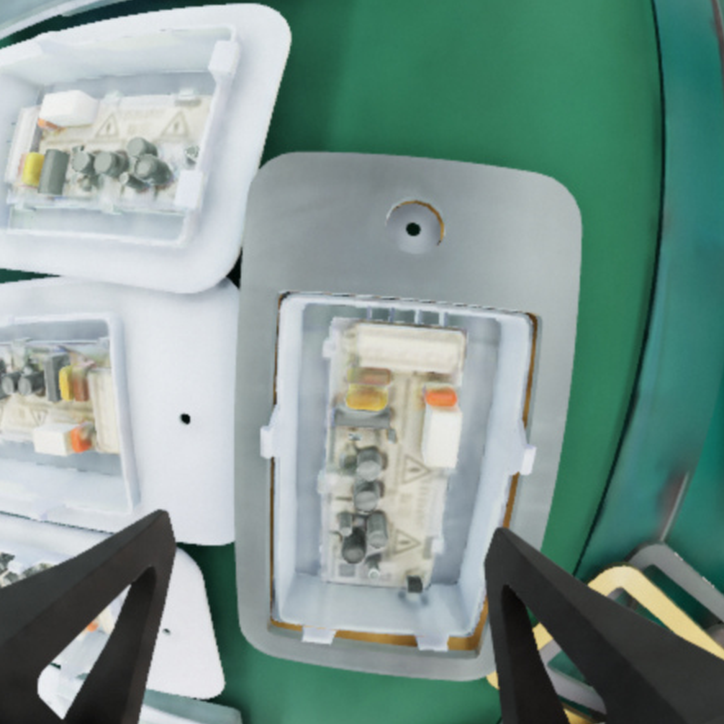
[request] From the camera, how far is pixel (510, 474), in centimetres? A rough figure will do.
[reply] It's 13 cm away.
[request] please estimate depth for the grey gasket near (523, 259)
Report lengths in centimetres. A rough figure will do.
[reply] I'd say 12 cm.
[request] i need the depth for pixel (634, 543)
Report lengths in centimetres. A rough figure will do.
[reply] Estimated at 17 cm.
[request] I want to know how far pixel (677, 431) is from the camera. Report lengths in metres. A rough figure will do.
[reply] Somewhere near 0.16 m.
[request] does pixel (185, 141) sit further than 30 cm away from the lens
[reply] No
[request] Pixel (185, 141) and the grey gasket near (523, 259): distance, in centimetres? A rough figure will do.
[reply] That's roughly 12 cm.
